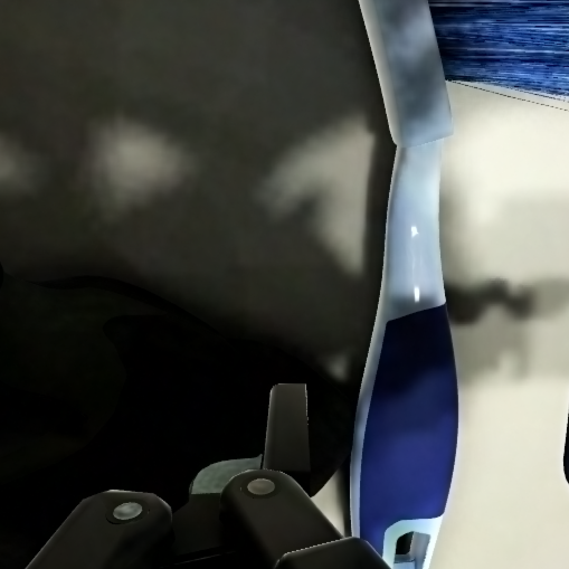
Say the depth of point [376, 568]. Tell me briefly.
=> The depth is 93 mm.
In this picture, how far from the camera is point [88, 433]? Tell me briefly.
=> Point [88, 433] sits about 208 mm away.
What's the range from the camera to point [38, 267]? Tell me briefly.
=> Looks like 227 mm.
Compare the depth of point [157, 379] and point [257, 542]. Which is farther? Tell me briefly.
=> Point [157, 379], it's more distant.
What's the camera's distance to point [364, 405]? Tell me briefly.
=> Around 216 mm.
